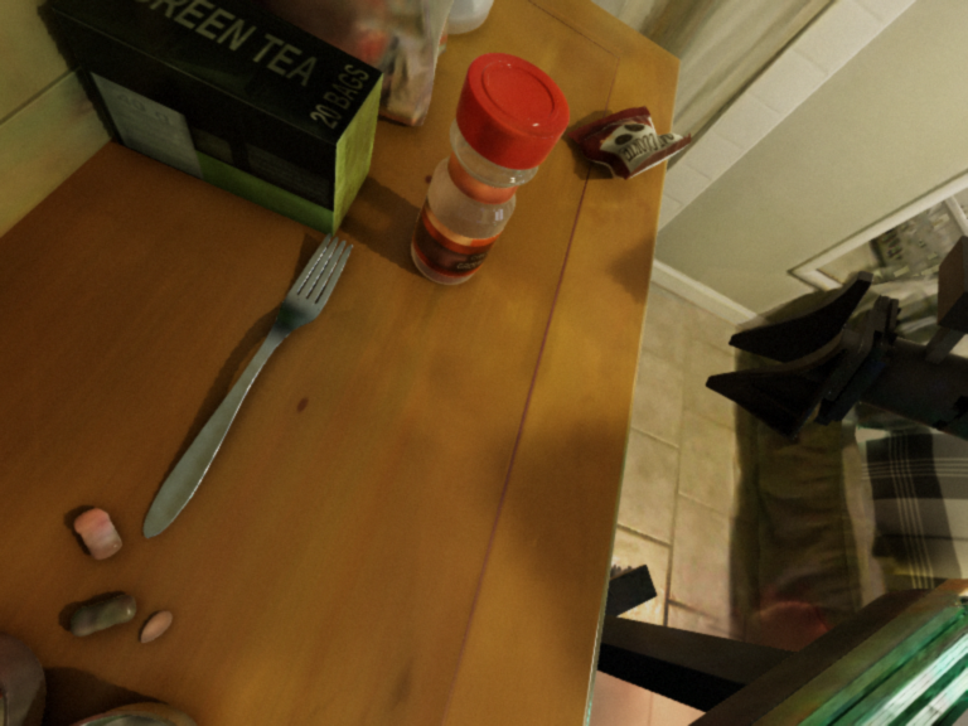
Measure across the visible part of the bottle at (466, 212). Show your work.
Actual size ≈ 4.9 cm
Edges: (428, 190), (501, 232)
Apparent size = √((501 − 428)² + (232 − 190)²) = 84 px
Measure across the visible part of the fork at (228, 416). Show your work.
Actual size ≈ 18.9 cm
Edges: (150, 537), (344, 240)
Apparent size = √((344 − 150)² + (537 − 240)²) = 355 px
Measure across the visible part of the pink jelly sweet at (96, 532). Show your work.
Actual size ≈ 2.2 cm
Edges: (86, 511), (108, 556)
Apparent size = √((108 − 86)² + (556 − 511)²) = 50 px
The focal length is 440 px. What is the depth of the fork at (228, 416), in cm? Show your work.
Depth = focal length × actual size / apparent size = 440 × 18.9 / 355 = 23.4 cm
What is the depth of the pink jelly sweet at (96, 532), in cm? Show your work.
Depth = focal length × actual size / apparent size = 440 × 2.2 / 50 = 19.4 cm
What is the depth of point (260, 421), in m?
0.240
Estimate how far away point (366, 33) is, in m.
0.268
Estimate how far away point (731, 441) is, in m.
1.543
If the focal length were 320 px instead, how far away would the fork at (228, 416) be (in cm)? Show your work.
Depth = focal length × actual size / apparent size = 320 × 18.9 / 355 = 17.0 cm
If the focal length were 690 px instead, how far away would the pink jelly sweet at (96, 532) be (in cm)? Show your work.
Depth = focal length × actual size / apparent size = 690 × 2.2 / 50 = 30.4 cm
